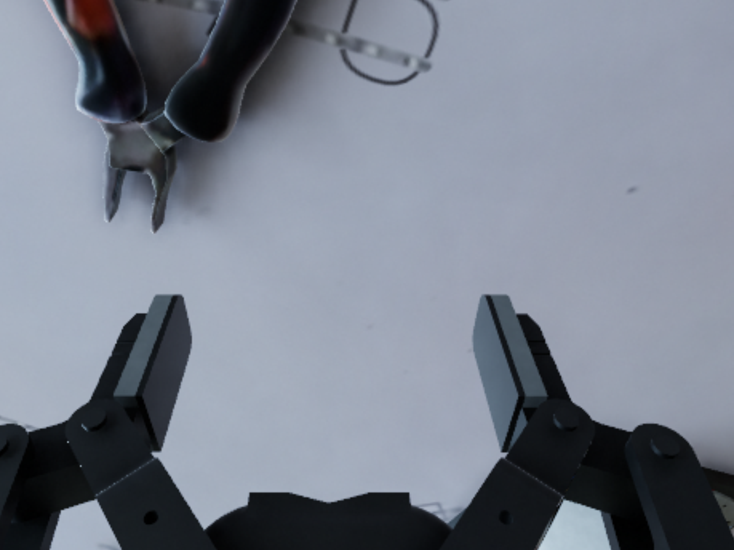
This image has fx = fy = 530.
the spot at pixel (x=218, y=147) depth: 24.6 cm
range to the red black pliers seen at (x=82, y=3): 18.5 cm
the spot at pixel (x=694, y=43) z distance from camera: 22.3 cm
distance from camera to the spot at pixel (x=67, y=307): 31.1 cm
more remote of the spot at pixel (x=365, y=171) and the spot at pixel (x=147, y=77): the spot at pixel (x=365, y=171)
